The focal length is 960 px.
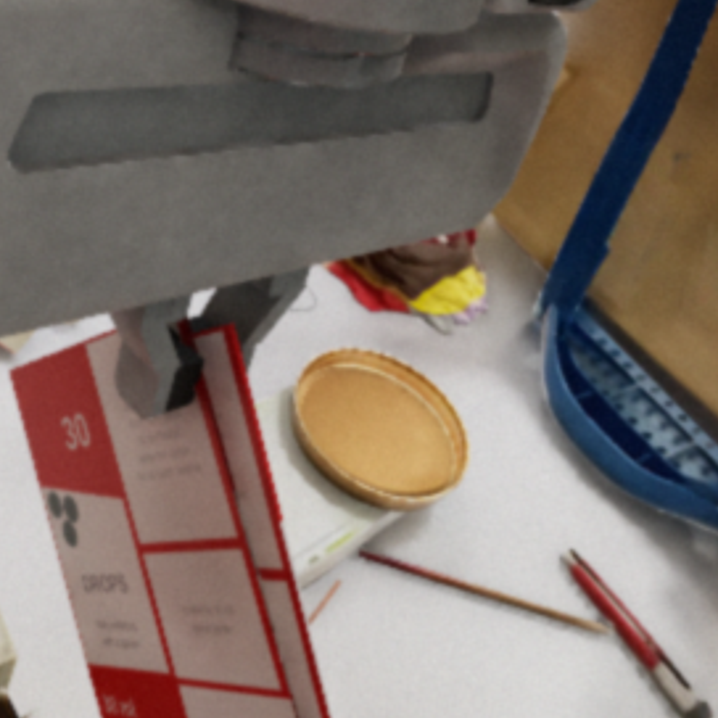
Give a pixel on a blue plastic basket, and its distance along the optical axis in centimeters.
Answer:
(632,447), 90.0 centimeters

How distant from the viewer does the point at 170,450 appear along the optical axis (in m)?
0.275

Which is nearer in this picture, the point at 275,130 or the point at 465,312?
the point at 275,130

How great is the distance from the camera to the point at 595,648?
2.430ft

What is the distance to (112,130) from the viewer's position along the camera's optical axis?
0.179 metres

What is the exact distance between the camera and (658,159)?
893 millimetres

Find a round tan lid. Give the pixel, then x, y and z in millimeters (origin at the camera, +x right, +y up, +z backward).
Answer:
(402, 413), at (34, -40, -785)

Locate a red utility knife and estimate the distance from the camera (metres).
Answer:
[634, 629], 0.751 metres

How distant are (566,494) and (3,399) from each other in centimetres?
46.2

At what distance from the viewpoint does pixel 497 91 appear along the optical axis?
0.854 ft

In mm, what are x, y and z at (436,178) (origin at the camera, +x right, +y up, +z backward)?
(21, 51, -264)

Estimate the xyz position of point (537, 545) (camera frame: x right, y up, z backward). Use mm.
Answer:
(137, -140, -789)

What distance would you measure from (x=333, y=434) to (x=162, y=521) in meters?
0.454

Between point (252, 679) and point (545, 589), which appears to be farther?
point (545, 589)

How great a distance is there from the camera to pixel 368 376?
79.9 cm

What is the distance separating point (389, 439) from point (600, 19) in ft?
1.544

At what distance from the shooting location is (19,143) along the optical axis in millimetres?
166

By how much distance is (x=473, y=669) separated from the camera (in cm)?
68.6

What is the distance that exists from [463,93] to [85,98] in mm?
118

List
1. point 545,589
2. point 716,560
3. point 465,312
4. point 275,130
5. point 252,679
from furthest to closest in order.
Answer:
point 465,312 → point 716,560 → point 545,589 → point 252,679 → point 275,130
